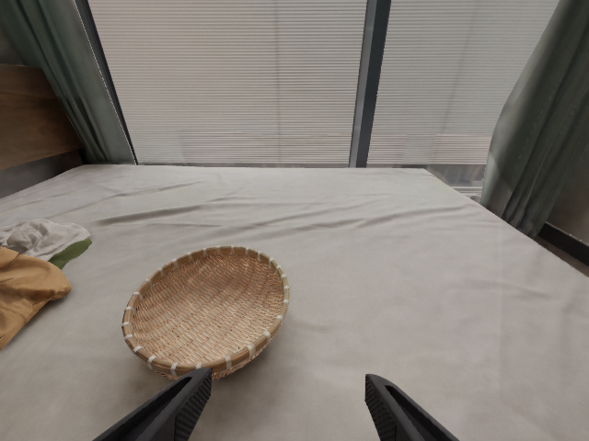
Prompt: Check whether the woven basket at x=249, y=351 lies right of the TCP.
Response: no

Prompt: In order to align with the spot at x=254, y=427, should the arm translate left or right?
Response: left

Prompt: What is the projected distance from the fingertips to the woven basket along the approach direction in inches? Roughly is fine. Just the number.
Response: 10

Prompt: Does the spot at x=325, y=350 lie left or right of the jaws?
Response: right

Prompt: How far would the fingers have to move in a straight line to touch the spot at x=358, y=367 in inches? Roughly is fine. Just the number.
Response: 15

